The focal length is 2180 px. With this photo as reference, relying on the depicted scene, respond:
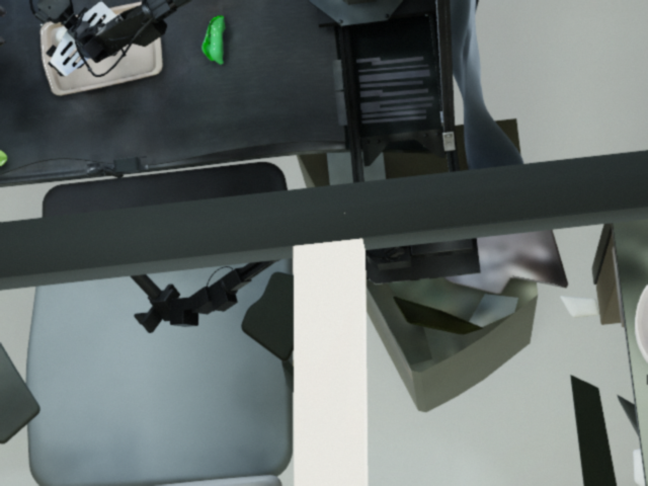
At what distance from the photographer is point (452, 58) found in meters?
3.587

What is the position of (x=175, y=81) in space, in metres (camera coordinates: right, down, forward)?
(-0.281, -0.306, 4.125)

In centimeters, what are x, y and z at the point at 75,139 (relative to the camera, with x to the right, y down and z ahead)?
(-46.9, -19.6, 411.4)

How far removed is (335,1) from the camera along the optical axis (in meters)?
4.094

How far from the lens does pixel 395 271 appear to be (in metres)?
3.993

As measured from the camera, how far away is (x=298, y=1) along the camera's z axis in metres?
4.143

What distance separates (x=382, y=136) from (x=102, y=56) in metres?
0.546

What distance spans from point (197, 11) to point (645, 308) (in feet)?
3.433

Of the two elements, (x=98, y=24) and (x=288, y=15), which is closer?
(x=98, y=24)

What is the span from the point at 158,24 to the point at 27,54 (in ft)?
1.358

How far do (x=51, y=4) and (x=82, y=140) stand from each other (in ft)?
0.992

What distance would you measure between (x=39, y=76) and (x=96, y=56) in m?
0.261

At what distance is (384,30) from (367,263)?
0.457 m

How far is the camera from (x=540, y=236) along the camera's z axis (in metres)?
4.193

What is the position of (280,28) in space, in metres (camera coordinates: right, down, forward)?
(-0.082, -0.406, 4.134)

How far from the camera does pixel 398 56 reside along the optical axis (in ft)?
13.479

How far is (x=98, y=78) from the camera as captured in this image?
4133 mm

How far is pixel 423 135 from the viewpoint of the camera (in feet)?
13.349

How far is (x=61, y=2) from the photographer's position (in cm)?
392.8

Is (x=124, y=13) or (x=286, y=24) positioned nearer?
(x=124, y=13)
